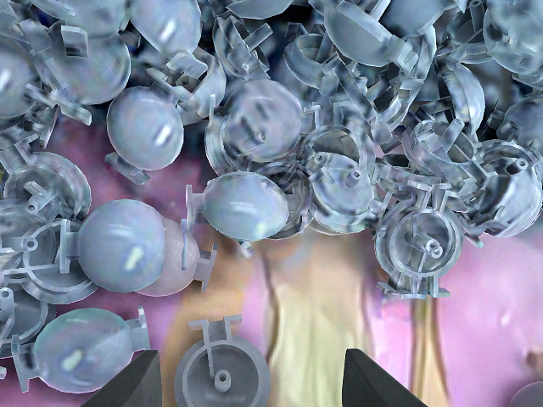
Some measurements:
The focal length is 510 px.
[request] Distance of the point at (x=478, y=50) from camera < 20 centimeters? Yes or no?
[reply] yes
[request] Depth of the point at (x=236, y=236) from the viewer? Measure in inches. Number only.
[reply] 5.2
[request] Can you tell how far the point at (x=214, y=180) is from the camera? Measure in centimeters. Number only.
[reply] 14.3
